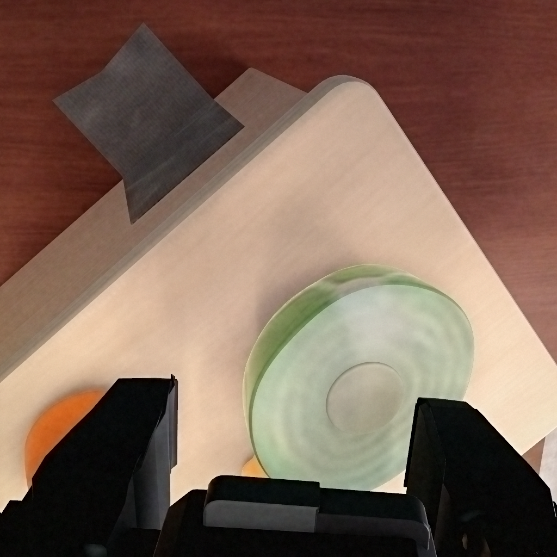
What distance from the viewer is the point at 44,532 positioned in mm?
88

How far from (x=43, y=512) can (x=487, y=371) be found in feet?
0.478

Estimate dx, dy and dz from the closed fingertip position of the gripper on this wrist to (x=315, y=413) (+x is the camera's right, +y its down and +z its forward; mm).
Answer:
(5, 0, 6)

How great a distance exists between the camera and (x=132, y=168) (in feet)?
0.789

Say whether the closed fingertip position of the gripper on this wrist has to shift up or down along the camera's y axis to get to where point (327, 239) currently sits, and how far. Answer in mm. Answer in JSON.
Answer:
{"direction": "up", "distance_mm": 41}

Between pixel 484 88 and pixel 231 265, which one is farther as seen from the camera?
pixel 484 88

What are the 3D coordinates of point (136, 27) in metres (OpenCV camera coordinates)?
(-0.051, -0.090, 0.223)

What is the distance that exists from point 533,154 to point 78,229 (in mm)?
204

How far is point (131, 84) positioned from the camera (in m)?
0.230

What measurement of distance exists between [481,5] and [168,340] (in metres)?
0.192

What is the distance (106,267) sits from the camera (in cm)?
17.9

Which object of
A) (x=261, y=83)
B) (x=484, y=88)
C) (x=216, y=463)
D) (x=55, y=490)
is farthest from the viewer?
(x=484, y=88)

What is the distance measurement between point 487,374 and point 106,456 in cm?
13.4

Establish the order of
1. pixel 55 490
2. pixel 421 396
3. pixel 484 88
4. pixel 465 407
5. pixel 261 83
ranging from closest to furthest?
1. pixel 55 490
2. pixel 465 407
3. pixel 421 396
4. pixel 261 83
5. pixel 484 88

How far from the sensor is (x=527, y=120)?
11.04 inches

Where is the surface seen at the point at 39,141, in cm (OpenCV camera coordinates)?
(-8.8, -5.0, 23.0)

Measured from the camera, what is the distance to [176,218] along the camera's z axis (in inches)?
6.03

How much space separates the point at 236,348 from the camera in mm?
169

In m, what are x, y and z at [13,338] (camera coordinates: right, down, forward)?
(-0.080, 0.018, 0.188)

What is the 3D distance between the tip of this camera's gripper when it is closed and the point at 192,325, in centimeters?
4.1

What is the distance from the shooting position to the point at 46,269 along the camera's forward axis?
0.220 metres

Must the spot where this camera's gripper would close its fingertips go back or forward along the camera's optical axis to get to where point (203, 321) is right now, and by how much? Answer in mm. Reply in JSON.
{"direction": "forward", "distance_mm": 27}

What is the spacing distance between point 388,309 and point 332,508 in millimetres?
80

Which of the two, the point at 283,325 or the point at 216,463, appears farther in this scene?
the point at 216,463

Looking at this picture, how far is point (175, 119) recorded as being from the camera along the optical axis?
239mm

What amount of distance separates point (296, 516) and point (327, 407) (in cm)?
8.2

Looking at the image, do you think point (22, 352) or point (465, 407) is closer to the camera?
point (465, 407)
